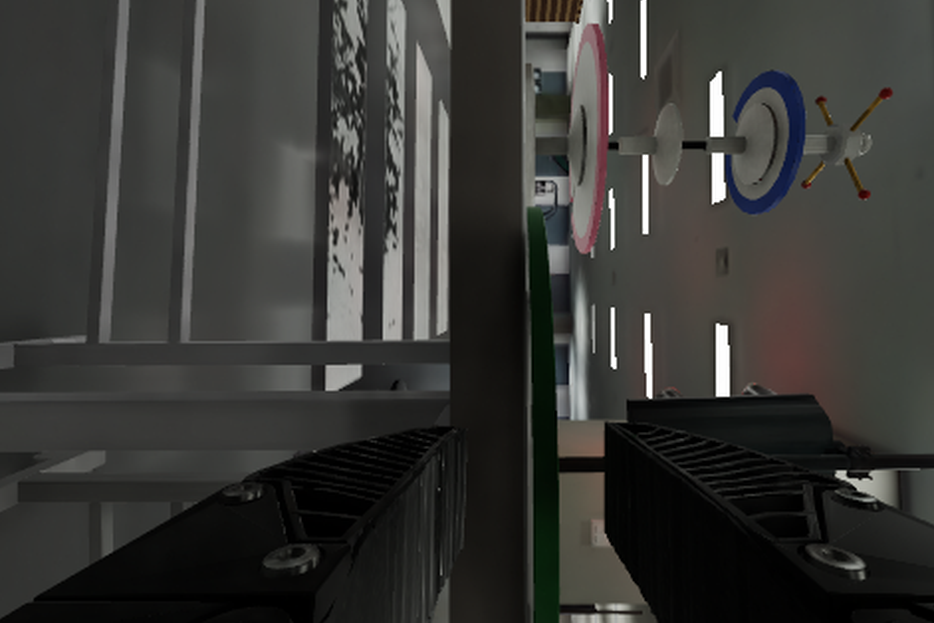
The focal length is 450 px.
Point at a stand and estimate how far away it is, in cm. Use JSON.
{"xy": [746, 153], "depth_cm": 45.5}
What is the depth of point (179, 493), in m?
0.594
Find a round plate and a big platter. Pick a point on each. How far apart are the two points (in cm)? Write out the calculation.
Round plate: pixel (790, 139), depth ≈ 40.4 cm
Big platter: pixel (595, 195), depth ≈ 37.6 cm
Offset across the image ≈ 18.8 cm
Depth offset = 40.4 - 37.6 = 2.8 cm
Distance = √(offset across the image² + depth offset²) = √(18.8² + 2.8²) = 19.0 cm
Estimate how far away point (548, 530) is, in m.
0.103
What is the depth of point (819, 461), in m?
1.530
